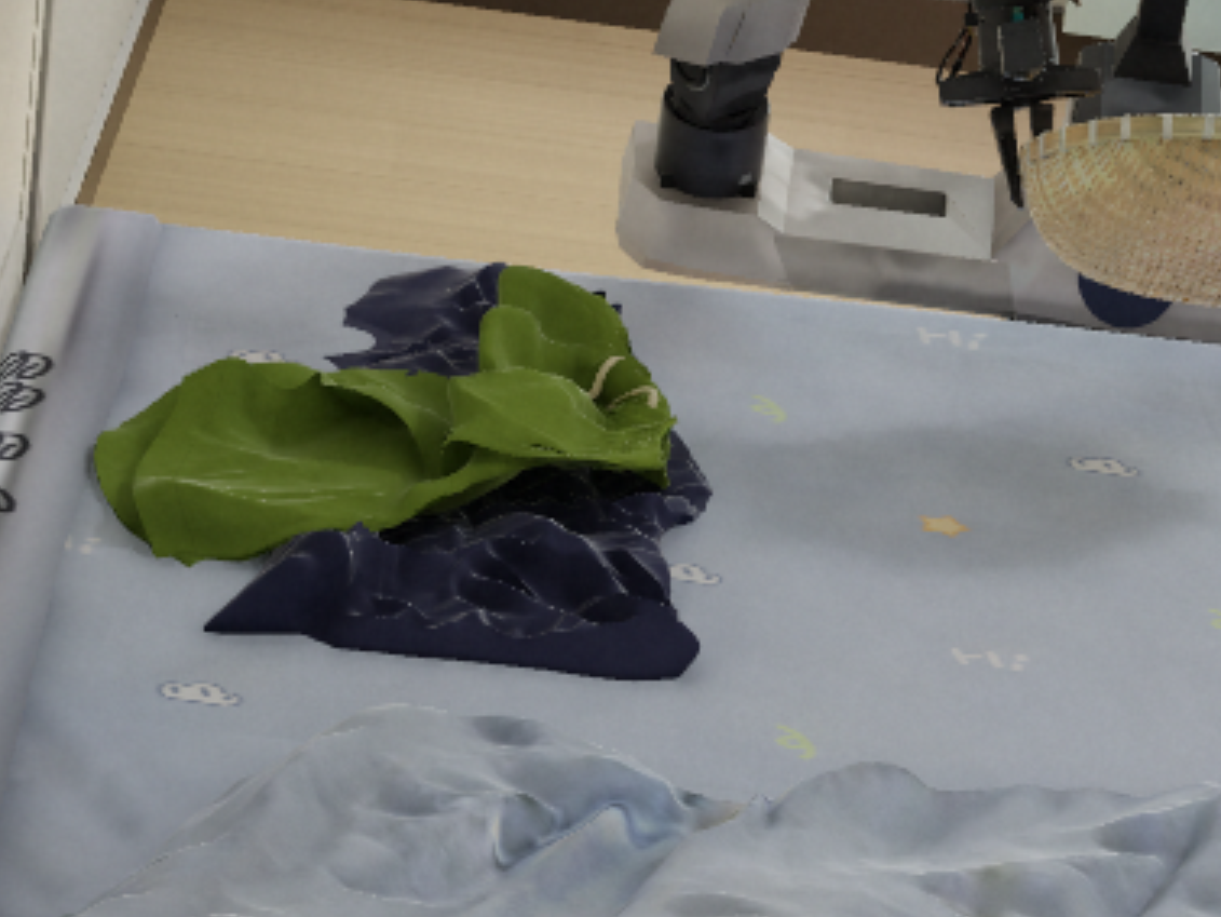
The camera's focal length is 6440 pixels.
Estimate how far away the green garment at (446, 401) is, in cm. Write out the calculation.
Actual size ≈ 39.8 cm
Edge pixels: (94, 462), (647, 367)
Size in pixels = sqrt((647 - 94)^2 + (462 - 367)^2) = 561 px
Depth = focal length * actual size / size in pixels = 6440 * 39.8 / 561 = 456.9 cm
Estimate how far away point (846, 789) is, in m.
3.928
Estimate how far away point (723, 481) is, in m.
4.492
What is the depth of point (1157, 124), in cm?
437.2
